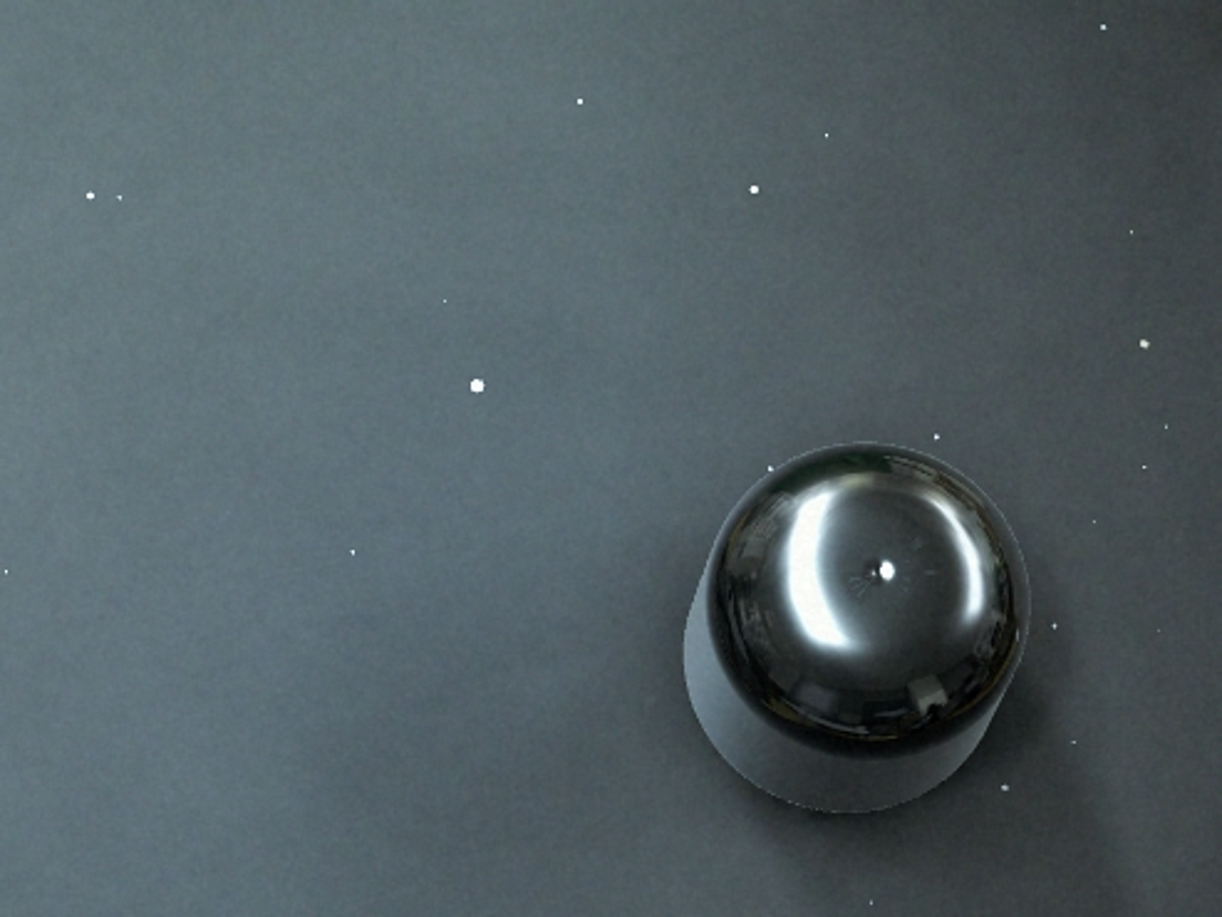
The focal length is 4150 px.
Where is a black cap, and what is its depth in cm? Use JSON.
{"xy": [863, 566], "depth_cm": 64.0}
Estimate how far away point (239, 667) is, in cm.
68.8
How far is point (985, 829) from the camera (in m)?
0.68
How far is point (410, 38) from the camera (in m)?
0.72
